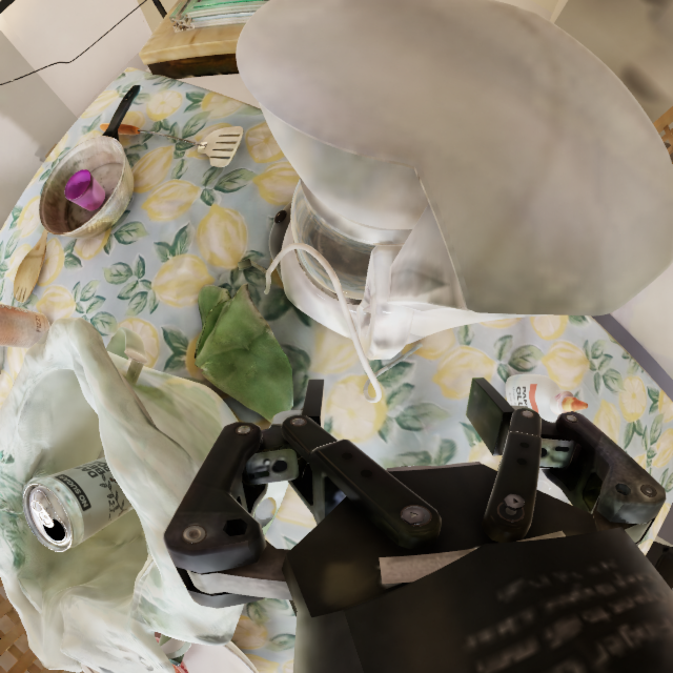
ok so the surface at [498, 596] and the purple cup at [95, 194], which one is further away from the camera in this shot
purple cup at [95, 194]
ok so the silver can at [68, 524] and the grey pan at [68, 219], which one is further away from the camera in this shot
grey pan
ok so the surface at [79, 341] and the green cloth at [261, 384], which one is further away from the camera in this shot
green cloth at [261, 384]
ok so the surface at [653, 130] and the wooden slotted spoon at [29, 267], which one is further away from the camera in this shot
wooden slotted spoon at [29, 267]
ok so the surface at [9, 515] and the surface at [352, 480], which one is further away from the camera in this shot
surface at [9, 515]
